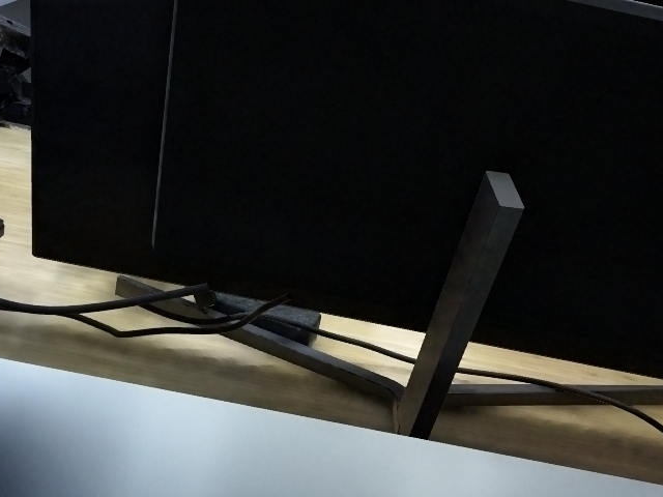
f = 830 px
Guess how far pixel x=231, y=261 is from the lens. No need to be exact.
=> Approximately 0.69 m
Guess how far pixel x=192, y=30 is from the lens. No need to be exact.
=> Approximately 0.58 m
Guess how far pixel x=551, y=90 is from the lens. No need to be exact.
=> Approximately 0.59 m
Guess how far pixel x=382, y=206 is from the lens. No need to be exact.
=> Approximately 0.65 m
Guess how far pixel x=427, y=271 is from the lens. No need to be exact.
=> Approximately 0.68 m
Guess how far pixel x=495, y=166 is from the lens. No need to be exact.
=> Approximately 0.62 m
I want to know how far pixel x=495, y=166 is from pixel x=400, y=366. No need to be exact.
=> Approximately 0.30 m
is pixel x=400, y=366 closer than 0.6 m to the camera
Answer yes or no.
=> No
